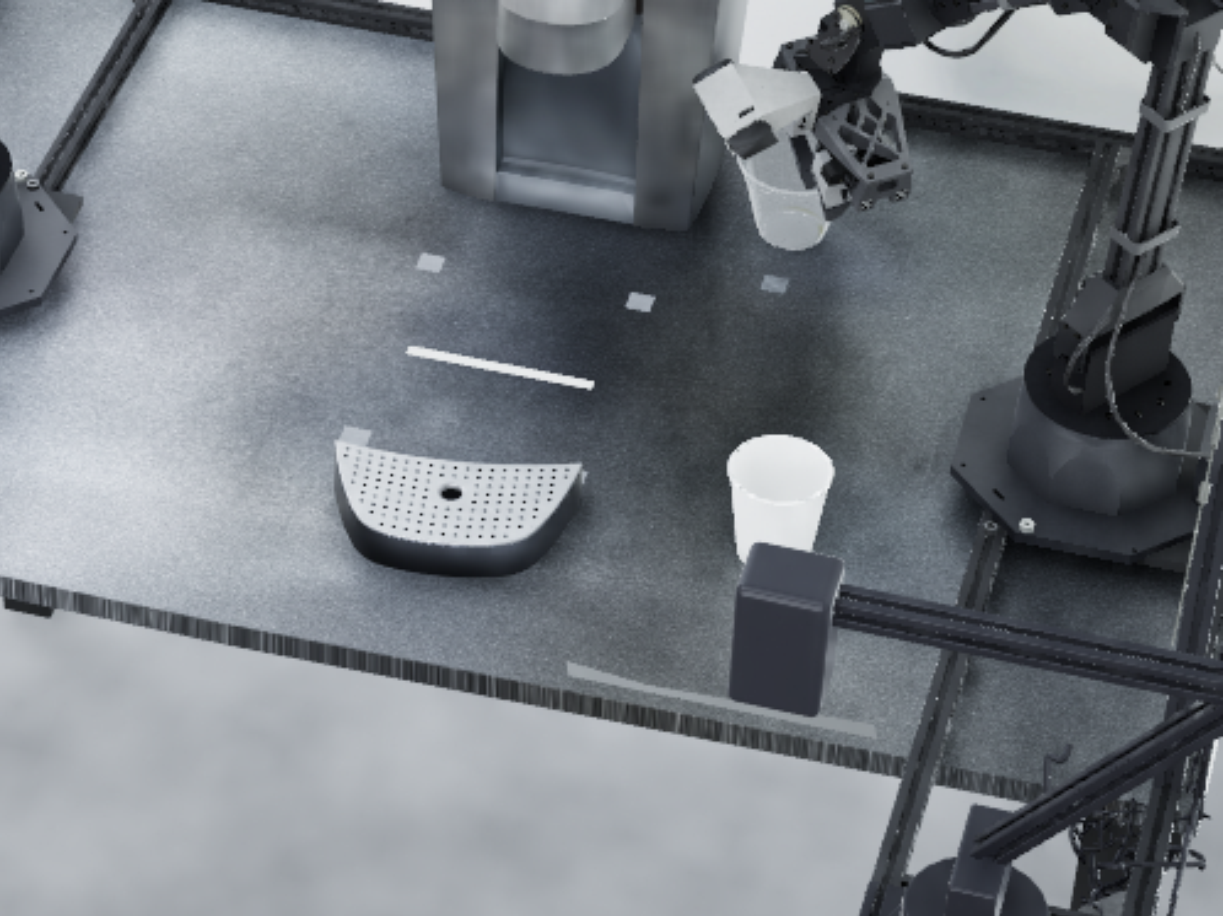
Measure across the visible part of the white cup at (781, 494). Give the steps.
Actual span ≈ 7.0 cm
Endpoints: (732, 501), (827, 489)
Span in the image = √((827 − 732)² + (501 − 489)²) = 96 px
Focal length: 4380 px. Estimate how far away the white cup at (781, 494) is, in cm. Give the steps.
Distance from the camera = focal length × actual span / span in the image = 4380 × 7.0 / 96 = 319.4 cm
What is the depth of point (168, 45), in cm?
371.9
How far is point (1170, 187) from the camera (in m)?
3.100
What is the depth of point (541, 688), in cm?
313.9
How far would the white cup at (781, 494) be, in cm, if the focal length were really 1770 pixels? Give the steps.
Distance from the camera = focal length × actual span / span in the image = 1770 × 7.0 / 96 = 129.1 cm
